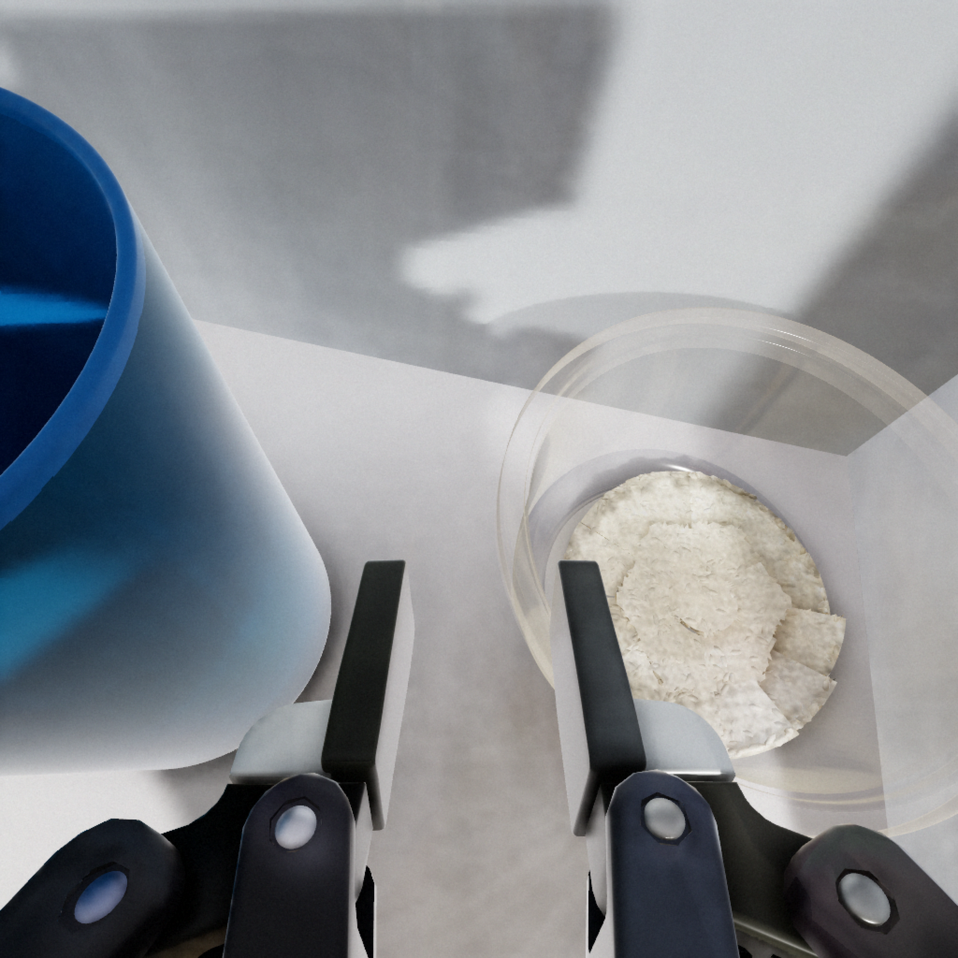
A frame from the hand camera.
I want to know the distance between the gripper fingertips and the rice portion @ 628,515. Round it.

12 centimetres

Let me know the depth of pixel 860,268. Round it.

17 centimetres

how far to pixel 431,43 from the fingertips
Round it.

13 centimetres

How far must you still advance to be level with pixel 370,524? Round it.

9 centimetres

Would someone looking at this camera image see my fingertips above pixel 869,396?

no

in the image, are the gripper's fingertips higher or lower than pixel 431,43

lower

